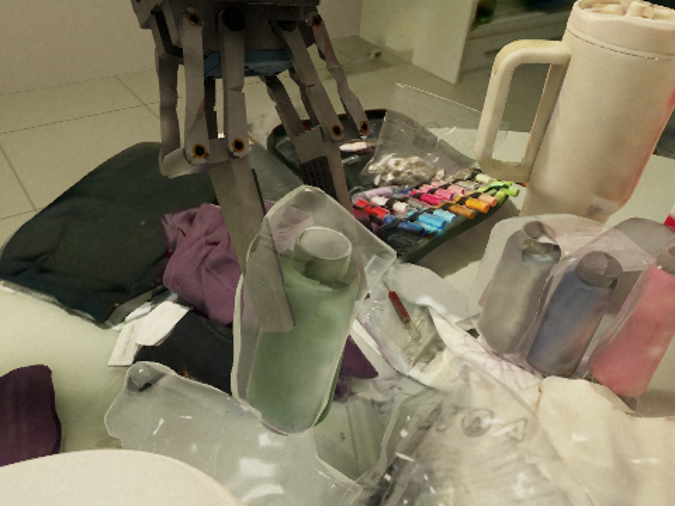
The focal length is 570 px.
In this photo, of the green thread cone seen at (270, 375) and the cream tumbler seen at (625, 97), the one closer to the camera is the green thread cone.
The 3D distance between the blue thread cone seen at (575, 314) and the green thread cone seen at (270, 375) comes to 10.0 inches.
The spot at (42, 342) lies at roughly 19.9 inches from the camera.
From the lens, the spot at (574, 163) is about 19.5 inches away.
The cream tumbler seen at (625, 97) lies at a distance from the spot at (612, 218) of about 12.0 inches.
